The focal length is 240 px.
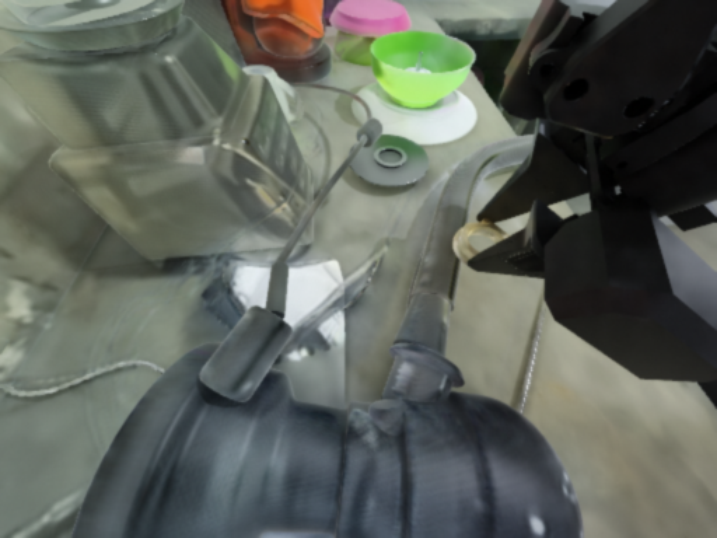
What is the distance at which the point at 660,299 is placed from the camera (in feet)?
0.22

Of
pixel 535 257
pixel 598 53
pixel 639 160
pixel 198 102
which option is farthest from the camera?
pixel 198 102

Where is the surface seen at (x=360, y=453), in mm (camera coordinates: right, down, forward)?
(1, 88, 116)

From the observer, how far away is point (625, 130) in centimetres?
7.7

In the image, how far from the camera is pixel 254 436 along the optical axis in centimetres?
10.9

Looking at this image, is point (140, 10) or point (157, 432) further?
point (140, 10)

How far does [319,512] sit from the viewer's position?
0.11 metres

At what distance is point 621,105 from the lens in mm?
72

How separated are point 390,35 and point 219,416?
1.815 feet

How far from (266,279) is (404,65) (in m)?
0.46

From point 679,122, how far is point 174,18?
0.819ft

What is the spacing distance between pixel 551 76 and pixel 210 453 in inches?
7.42

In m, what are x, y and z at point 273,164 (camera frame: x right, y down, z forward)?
(-0.076, -0.093, 0.216)

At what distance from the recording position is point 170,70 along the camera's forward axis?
0.488ft

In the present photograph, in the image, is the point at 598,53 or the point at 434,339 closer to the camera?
the point at 598,53

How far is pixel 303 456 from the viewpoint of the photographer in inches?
4.58

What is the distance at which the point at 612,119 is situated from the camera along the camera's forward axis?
0.248 ft
